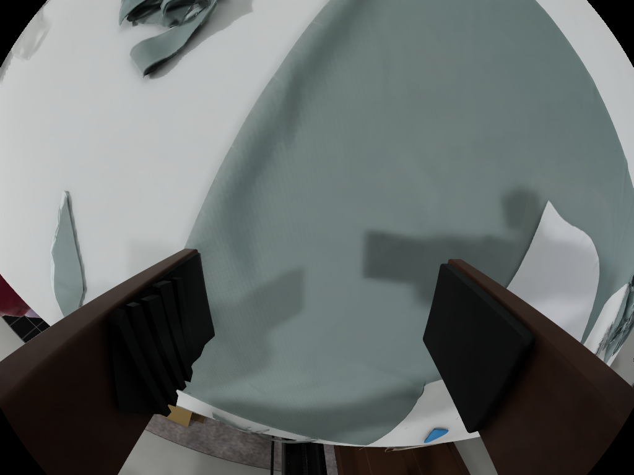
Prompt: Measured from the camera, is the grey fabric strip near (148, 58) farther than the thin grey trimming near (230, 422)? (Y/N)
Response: N.

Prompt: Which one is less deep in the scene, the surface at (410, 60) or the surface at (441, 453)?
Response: The surface at (410, 60).

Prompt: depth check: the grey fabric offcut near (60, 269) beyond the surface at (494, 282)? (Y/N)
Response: Y.

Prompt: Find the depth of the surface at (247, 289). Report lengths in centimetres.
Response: 13.5 centimetres.

